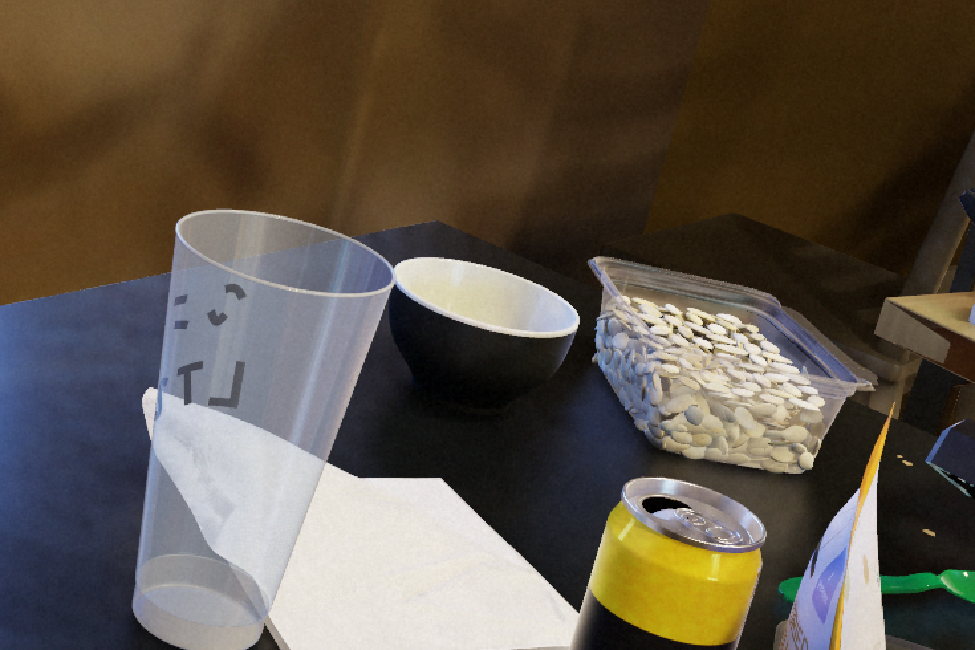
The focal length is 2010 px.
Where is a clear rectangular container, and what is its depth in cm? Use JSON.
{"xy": [846, 376], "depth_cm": 120.4}
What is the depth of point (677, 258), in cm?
266.2
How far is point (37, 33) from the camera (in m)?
2.041
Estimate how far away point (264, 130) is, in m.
2.412
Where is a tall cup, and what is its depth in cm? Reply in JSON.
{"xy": [232, 374], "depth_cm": 79.8}
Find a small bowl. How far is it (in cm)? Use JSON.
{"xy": [455, 321], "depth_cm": 113.8}
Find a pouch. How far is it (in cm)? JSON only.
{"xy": [823, 614], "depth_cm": 65.9}
